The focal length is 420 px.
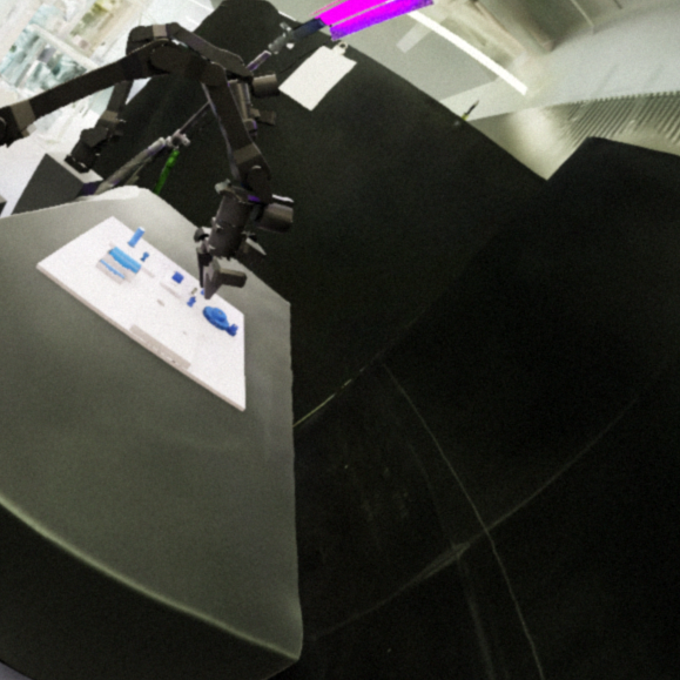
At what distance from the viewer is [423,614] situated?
2.506ft

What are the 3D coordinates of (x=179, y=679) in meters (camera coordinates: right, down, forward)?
(-0.157, 0.356, 0.319)

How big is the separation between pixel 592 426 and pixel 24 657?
1.047 metres

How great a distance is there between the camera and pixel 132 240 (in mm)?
745

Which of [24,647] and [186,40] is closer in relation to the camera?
[24,647]

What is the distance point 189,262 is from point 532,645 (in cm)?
110.1

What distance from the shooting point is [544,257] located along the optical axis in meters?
1.173

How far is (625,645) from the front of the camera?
42.0 centimetres

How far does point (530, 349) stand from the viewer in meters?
1.054

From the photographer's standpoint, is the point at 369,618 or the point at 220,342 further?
the point at 369,618

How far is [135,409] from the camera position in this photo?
45.3cm

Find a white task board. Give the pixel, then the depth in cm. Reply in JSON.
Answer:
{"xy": [150, 303], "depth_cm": 63.4}

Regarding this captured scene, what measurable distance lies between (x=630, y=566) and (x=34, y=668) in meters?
0.864

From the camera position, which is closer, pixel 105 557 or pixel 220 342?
pixel 105 557

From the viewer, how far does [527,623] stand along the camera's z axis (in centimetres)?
58.3

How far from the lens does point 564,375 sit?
3.074 ft

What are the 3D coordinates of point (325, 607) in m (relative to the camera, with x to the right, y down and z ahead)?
(-0.024, 0.715, 0.977)

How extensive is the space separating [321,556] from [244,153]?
104.6 cm
